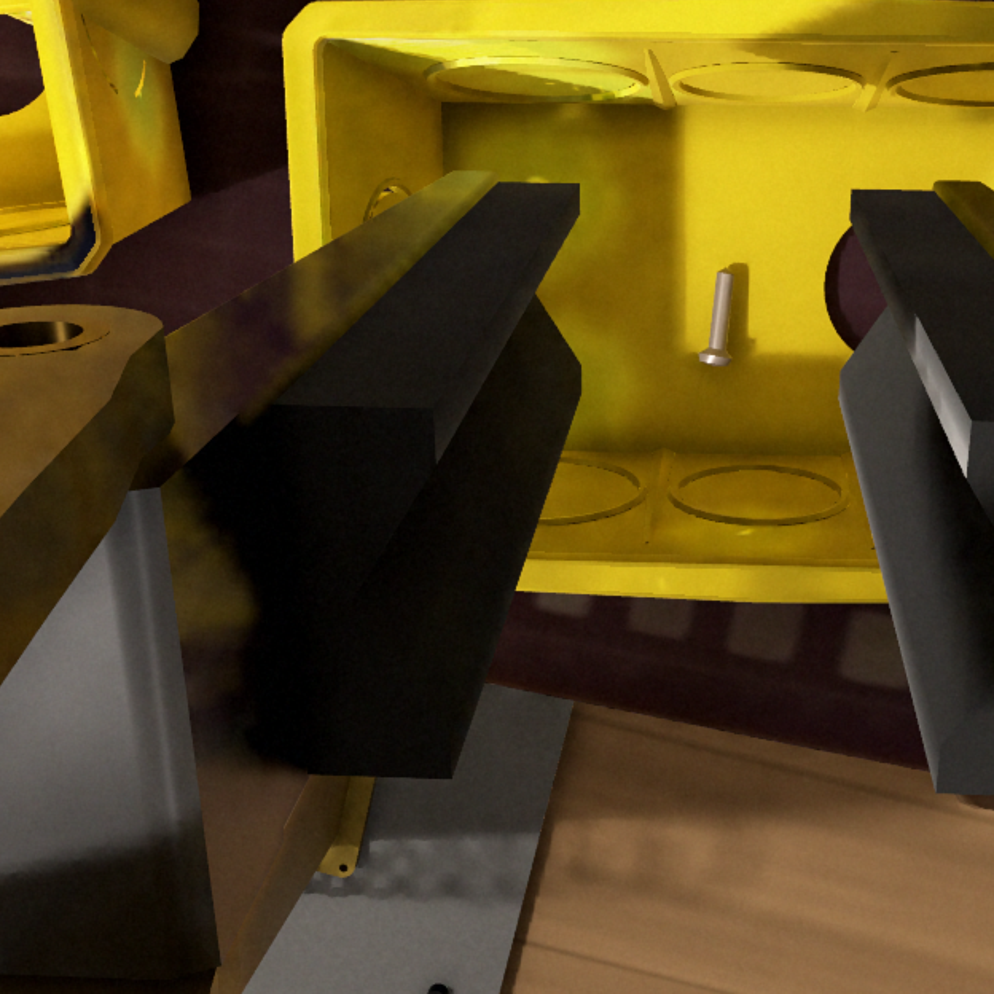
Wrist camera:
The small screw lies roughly 2.5 inches from the fingertips.
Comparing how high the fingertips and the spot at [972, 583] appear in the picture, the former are higher.
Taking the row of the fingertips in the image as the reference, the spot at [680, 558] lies below it.
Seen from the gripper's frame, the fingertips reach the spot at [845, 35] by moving 0.5 inches to the right, 0.9 inches up and 1.0 inches forward.
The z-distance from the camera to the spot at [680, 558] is 6.3 inches.
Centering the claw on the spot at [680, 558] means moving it 0.1 inches to the left and 1.4 inches down.
